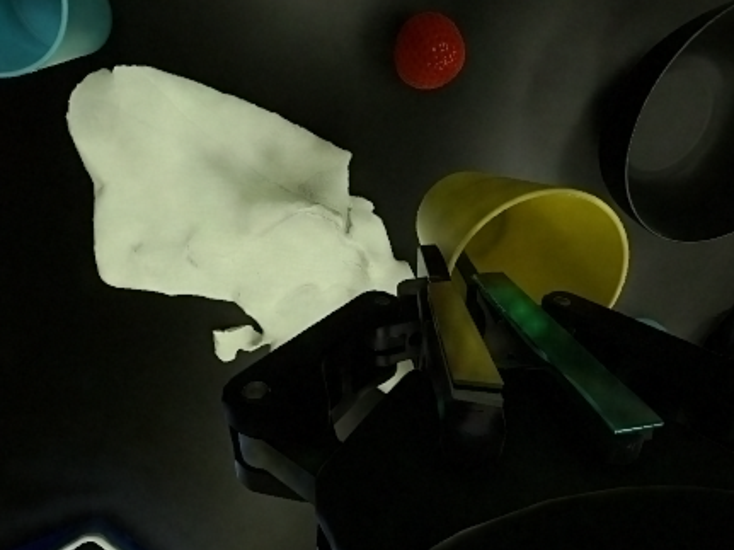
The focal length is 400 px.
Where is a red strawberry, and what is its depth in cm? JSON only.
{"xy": [421, 46], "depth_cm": 25.1}
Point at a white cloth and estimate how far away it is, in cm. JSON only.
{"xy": [280, 235], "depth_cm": 30.5}
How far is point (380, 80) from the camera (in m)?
0.299
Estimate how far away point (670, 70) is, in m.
0.323
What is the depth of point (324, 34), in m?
0.281
